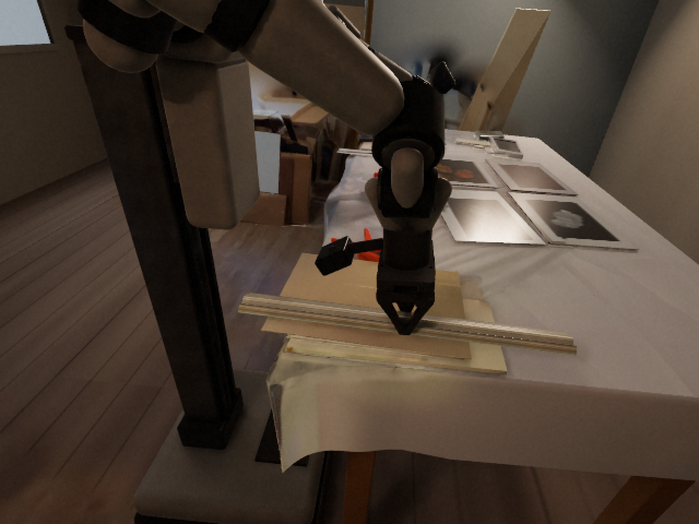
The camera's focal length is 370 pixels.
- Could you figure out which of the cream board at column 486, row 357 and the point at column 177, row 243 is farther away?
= point at column 177, row 243
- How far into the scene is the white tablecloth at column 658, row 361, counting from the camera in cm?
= 51.1
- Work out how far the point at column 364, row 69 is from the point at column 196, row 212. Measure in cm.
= 50.4
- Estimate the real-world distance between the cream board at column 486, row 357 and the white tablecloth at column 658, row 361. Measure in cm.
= 25.8
